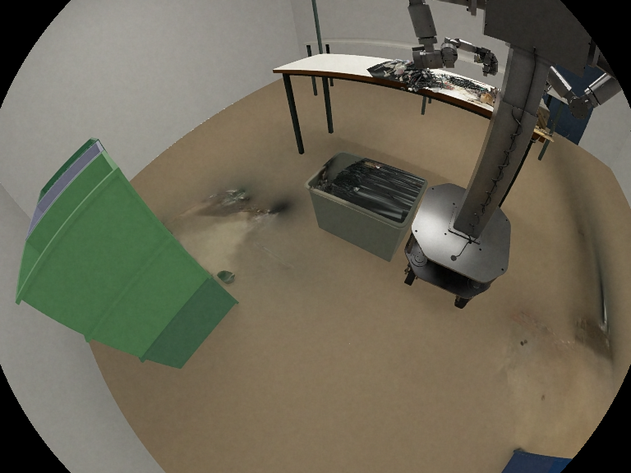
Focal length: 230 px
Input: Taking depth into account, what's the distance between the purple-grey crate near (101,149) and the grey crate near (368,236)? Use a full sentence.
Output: Between the purple-grey crate near (101,149) and the grey crate near (368,236), the distance is 1.481 meters.
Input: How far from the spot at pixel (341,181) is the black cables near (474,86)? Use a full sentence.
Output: The vector from the black cables near (474,86) to the spot at pixel (341,181) has a length of 1.008 meters.
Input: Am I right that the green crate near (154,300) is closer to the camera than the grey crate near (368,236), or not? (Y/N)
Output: Y.
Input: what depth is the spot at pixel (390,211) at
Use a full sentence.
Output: As far as I can tell, the spot at pixel (390,211) is 1.174 meters from the camera.
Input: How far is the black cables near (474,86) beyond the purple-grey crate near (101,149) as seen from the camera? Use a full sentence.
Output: The difference in camera distance, the black cables near (474,86) minus the purple-grey crate near (101,149), is 0.211 meters.
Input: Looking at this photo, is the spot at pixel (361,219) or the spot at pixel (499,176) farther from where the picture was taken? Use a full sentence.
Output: Between the spot at pixel (361,219) and the spot at pixel (499,176), the object deeper in the scene is the spot at pixel (361,219).
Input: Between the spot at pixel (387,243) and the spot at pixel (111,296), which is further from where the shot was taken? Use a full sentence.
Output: Of the spot at pixel (111,296) and the spot at pixel (387,243), the more distant from the viewpoint is the spot at pixel (387,243).
